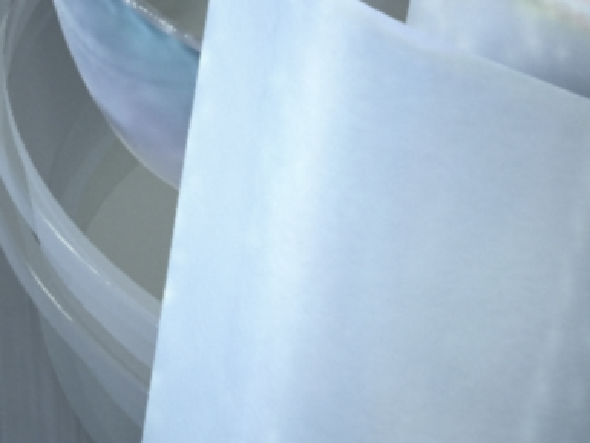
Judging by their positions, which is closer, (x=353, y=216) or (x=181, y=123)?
(x=353, y=216)

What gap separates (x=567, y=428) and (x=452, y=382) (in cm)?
2.1

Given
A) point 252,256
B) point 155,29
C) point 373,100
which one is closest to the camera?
point 373,100

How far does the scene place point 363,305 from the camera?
2.211 feet

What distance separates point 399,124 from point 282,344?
0.060m

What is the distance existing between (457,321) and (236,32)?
66 mm

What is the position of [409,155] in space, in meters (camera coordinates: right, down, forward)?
(0.019, -0.011, 0.651)

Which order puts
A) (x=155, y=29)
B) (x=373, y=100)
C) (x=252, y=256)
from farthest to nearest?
(x=155, y=29) > (x=252, y=256) > (x=373, y=100)

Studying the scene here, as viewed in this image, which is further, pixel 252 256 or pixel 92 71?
pixel 92 71

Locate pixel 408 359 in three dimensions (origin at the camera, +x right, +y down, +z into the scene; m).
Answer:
(0.019, 0.023, 0.676)

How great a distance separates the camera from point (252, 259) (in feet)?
2.273

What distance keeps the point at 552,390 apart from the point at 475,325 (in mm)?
17

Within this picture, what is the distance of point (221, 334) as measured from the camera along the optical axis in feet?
2.354

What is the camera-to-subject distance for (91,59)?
0.895m

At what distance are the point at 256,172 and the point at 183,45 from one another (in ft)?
0.591

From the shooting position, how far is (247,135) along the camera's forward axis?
0.688 m

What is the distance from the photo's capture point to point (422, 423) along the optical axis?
684 millimetres

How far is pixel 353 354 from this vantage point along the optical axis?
2.236 ft

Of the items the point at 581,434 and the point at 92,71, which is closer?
the point at 581,434

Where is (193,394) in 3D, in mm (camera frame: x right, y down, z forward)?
(-19, 32, 743)

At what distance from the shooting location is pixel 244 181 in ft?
2.270

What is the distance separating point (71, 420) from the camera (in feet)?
3.156
